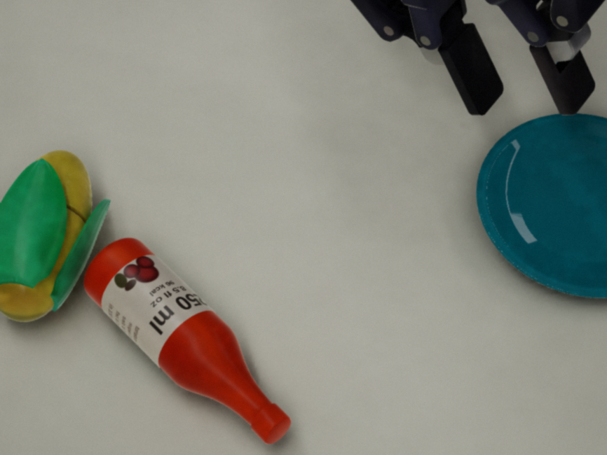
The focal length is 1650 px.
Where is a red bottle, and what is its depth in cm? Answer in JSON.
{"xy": [218, 353], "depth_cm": 66.3}
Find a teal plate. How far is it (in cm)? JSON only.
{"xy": [561, 190], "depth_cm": 75.0}
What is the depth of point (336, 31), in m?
0.817
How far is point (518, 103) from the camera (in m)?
0.791
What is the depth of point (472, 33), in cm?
72.1
